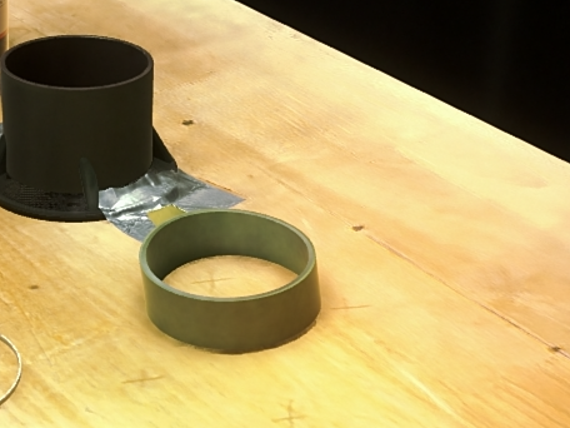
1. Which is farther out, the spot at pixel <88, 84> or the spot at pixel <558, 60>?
spot at pixel <558, 60>
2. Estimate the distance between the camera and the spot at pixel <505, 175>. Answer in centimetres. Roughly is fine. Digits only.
78
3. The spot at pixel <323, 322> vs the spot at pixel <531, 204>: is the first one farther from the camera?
nope
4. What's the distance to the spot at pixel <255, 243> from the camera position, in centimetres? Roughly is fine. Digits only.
68
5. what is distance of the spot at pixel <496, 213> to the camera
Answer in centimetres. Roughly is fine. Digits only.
74
